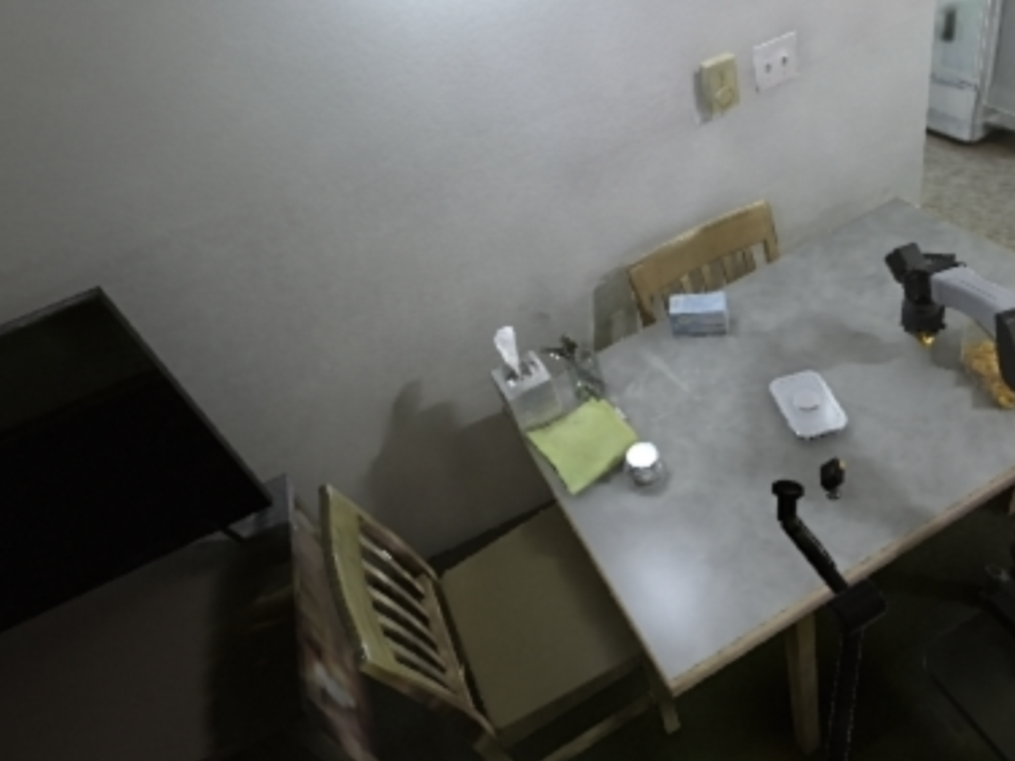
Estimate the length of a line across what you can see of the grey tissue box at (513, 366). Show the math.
True size ~ 23.8 cm
Opposite edges: (496, 334), (546, 425)
Size in the image = sqrt((546 - 496)**2 + (425 - 334)**2) = 104 px
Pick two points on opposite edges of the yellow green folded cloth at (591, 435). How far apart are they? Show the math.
True size ~ 19.7 cm
Opposite edges: (550, 463), (623, 415)
Size in the image = sqrt((623 - 550)**2 + (463 - 415)**2) = 87 px
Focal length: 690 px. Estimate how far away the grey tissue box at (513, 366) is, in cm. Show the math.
Depth = focal length * true size / size in the image = 690 * 23.8 / 104 = 157.9 cm
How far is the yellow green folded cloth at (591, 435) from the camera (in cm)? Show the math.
Depth = focal length * true size / size in the image = 690 * 19.7 / 87 = 156.2 cm
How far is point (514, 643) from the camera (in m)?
1.53
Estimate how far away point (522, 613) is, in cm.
157.9
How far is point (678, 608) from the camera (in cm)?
118.7
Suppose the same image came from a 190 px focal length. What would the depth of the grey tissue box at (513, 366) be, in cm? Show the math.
Depth = focal length * true size / size in the image = 190 * 23.8 / 104 = 43.5 cm
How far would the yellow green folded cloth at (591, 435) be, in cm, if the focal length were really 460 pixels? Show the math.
Depth = focal length * true size / size in the image = 460 * 19.7 / 87 = 104.2 cm
